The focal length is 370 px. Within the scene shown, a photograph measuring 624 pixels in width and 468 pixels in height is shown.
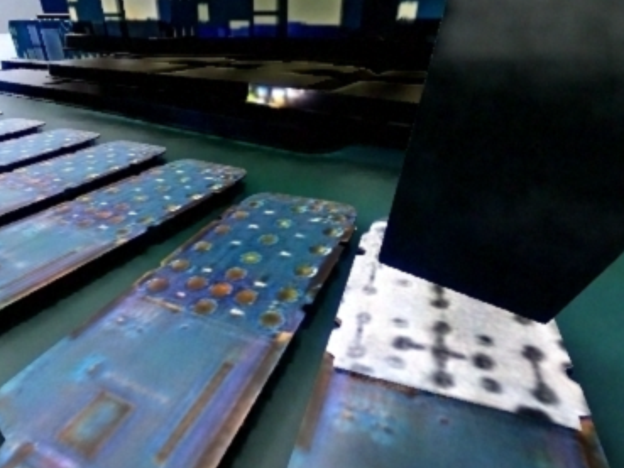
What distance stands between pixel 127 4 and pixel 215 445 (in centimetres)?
33.8

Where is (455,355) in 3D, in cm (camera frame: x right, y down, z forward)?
(3.0, 2.6, 8.5)

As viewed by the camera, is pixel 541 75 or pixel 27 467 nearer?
pixel 541 75

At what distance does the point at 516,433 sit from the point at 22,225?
0.154 m

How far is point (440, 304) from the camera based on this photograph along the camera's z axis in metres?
0.099

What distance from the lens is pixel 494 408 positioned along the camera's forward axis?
2.92 inches

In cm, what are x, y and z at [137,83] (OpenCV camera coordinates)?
(-14.0, -11.8, 28.2)

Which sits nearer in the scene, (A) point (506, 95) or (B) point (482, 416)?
(A) point (506, 95)

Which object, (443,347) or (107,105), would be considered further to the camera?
(107,105)

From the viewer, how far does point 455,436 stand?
0.069m

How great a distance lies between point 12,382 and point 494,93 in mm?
96

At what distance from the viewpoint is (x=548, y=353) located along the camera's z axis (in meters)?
0.087

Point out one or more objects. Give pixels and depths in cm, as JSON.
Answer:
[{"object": "full black tray", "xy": [202, 24], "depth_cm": 27.4}]

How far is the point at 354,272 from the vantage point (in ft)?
0.362

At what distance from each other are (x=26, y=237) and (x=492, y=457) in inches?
5.55

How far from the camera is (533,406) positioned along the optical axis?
0.246 feet

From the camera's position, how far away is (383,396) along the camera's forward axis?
0.076 metres

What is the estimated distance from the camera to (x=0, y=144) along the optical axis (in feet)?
0.644
